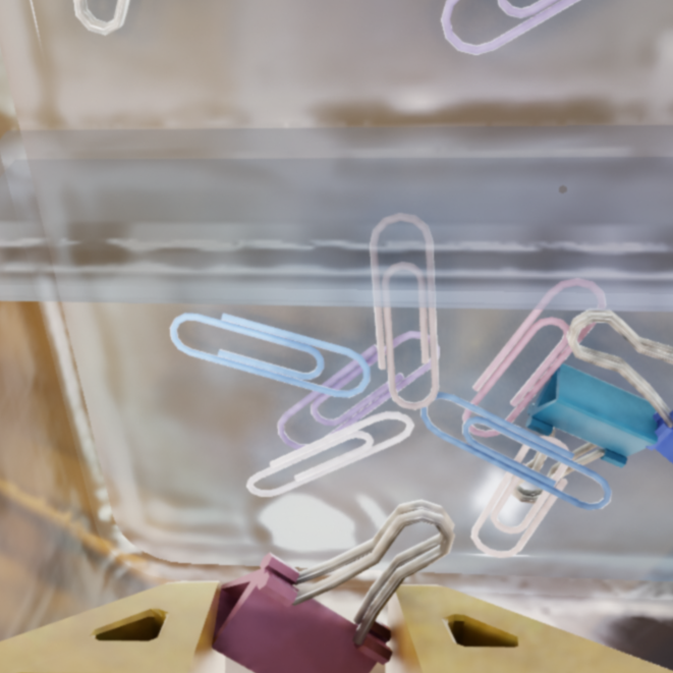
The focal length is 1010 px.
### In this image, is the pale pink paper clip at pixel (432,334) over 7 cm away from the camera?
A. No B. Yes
B

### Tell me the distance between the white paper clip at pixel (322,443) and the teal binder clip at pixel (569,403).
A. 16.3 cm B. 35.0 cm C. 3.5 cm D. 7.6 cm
C

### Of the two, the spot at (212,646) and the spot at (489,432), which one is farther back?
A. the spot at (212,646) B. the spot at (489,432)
B

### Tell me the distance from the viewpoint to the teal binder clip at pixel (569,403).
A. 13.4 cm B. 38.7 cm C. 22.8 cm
A

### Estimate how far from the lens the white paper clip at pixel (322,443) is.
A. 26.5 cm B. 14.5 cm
B

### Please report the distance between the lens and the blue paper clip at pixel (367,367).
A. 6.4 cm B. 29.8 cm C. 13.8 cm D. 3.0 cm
C

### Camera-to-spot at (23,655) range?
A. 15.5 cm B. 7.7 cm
B

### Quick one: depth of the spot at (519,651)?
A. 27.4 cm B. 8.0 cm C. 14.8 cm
B

